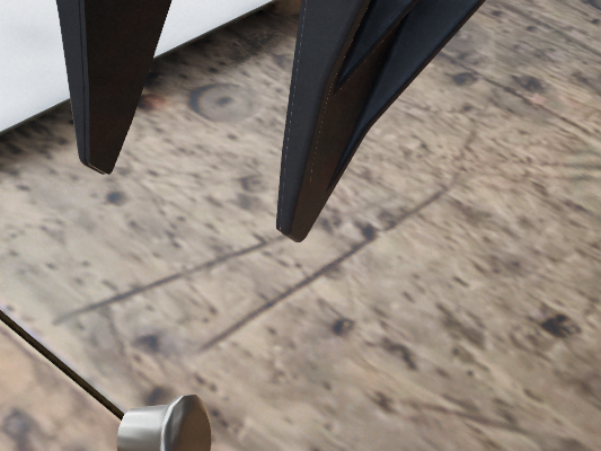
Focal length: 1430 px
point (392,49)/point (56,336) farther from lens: point (56,336)
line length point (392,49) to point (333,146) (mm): 26
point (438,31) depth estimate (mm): 301
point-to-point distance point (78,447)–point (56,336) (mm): 36
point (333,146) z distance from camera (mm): 294
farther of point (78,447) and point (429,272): point (429,272)
